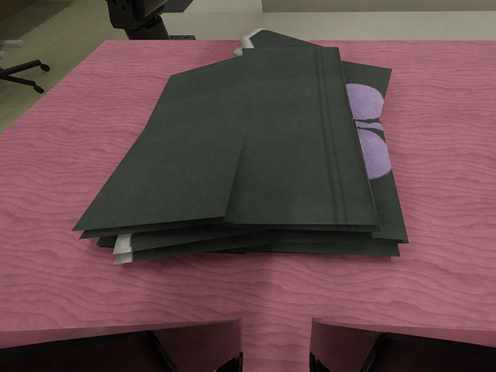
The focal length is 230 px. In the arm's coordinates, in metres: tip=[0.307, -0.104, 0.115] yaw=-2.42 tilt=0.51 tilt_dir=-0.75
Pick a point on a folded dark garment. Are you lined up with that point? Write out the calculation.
Folded dark garment: pixel (215, 172)
Where the gripper would land: (279, 342)
Gap right in the image ≈ -0.031 m
Gap up in the image ≈ 0.071 m
Image right, in the arm's axes = (cos(yaw), sin(yaw)) = (cos(-2.42), sin(-2.42)) = (-0.751, -0.661)
Image up, in the arm's axes = (-sin(yaw), cos(yaw)) = (0.661, -0.751)
Move = gap right × image right + gap up × image up = -0.031 × (-0.751, -0.661) + 0.071 × (0.661, -0.751) = (0.070, -0.033) m
New position = tip + move = (0.307, -0.104) + (0.070, -0.033) = (0.377, -0.137) m
Length of the move = √(0.070² + (-0.033)²) = 0.077 m
Lined up (within 0.02 m)? 0.077 ≥ 0.02, so no
